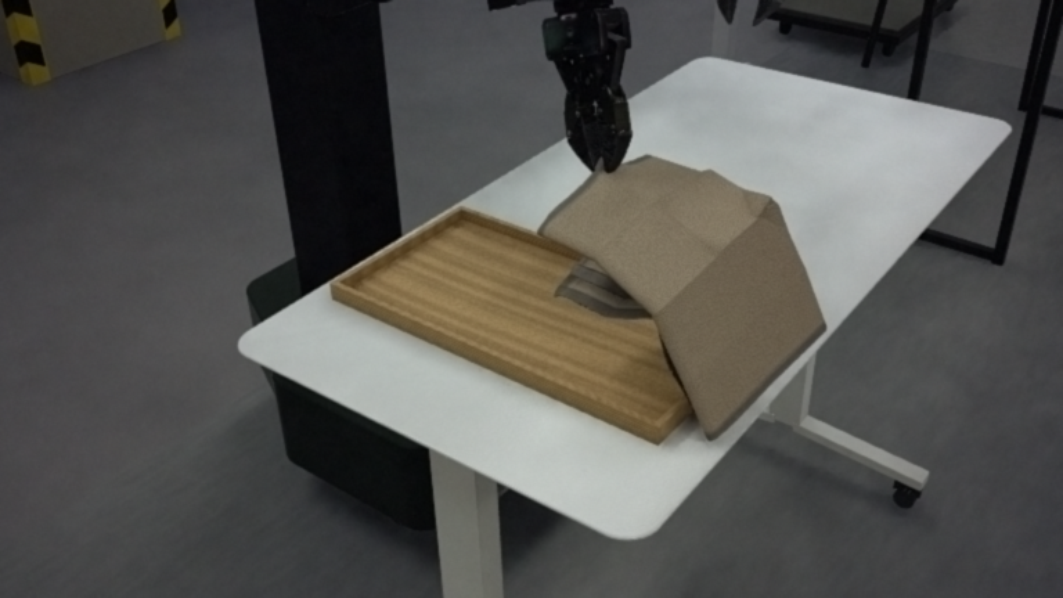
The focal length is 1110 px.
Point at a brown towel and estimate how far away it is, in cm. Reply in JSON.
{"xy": [717, 345], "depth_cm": 115.8}
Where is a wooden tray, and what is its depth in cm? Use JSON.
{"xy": [669, 422], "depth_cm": 118.9}
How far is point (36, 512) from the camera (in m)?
2.242
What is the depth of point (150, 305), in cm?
288.8
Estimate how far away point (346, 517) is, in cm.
222.3
